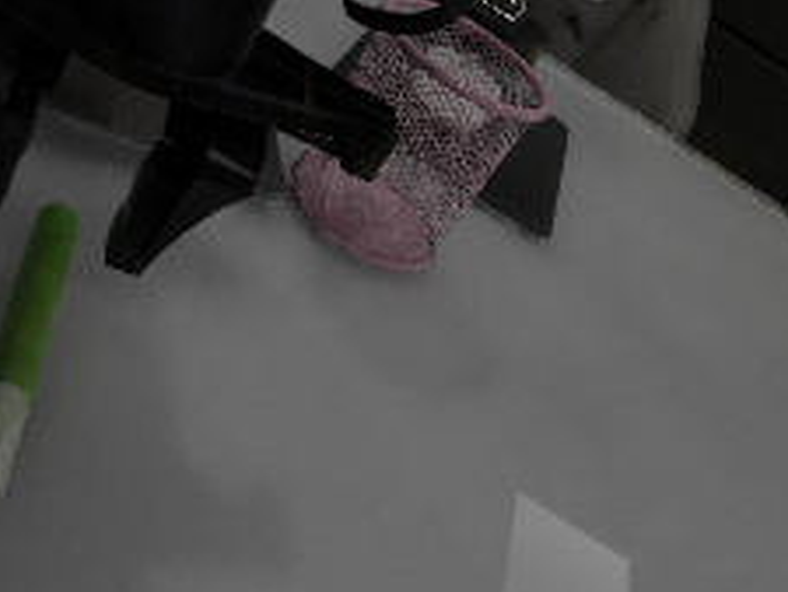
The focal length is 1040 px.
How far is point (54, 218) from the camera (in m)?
0.355
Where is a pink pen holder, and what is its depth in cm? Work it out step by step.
Position in the image: (341, 222)
Endpoints: (329, 237), (492, 35)
Size in pixels = sqrt((492 - 329)**2 + (237 - 35)**2) = 260 px
True size ~ 12.4 cm
Depth = focal length * true size / size in pixels = 1040 * 12.4 / 260 = 49.6 cm
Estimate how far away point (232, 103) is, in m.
0.290
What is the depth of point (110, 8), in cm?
26.8
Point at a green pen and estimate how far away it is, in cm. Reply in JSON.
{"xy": [33, 303], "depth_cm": 31.8}
